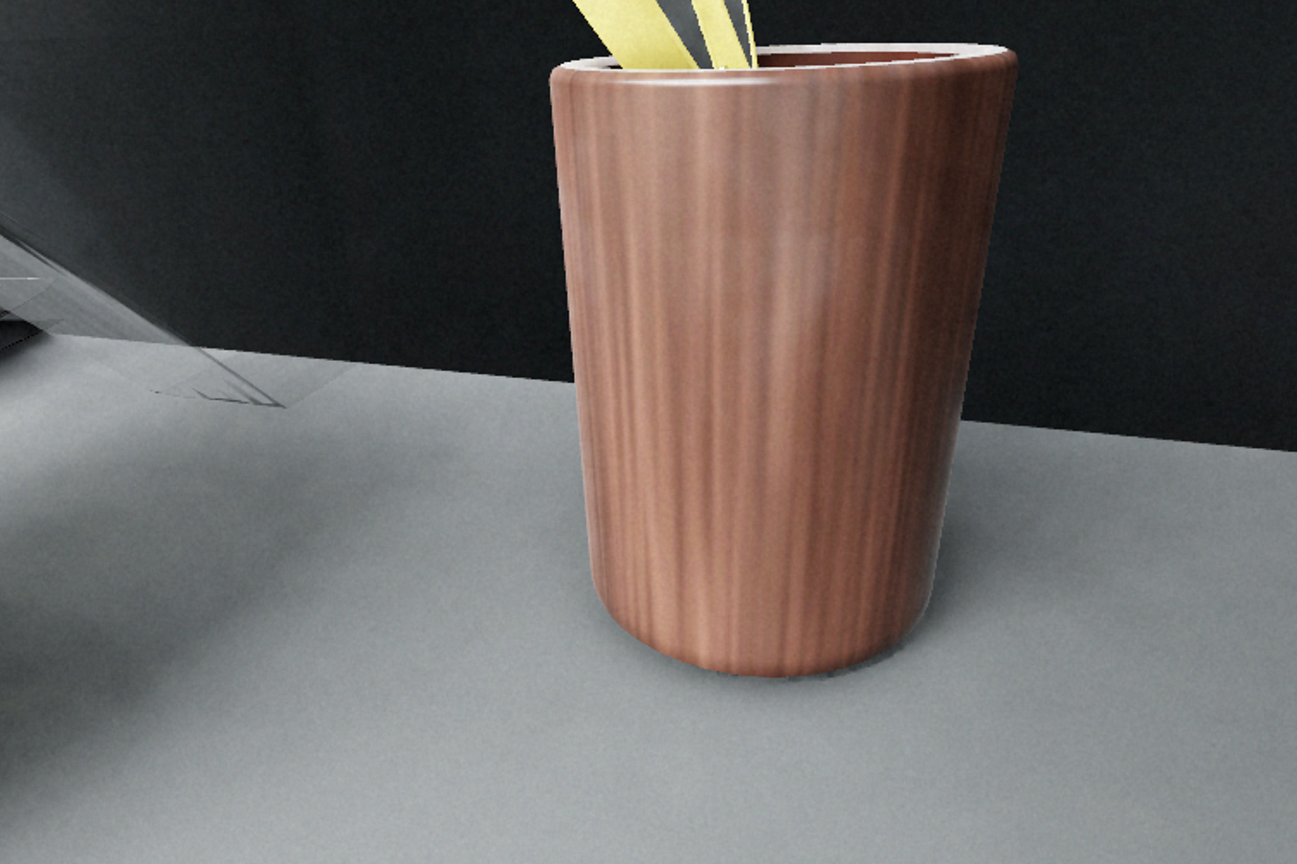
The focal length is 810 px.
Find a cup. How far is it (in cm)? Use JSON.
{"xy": [754, 230], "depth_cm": 11.6}
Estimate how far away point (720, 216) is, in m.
0.116
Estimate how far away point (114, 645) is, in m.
0.175
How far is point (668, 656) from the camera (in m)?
0.165
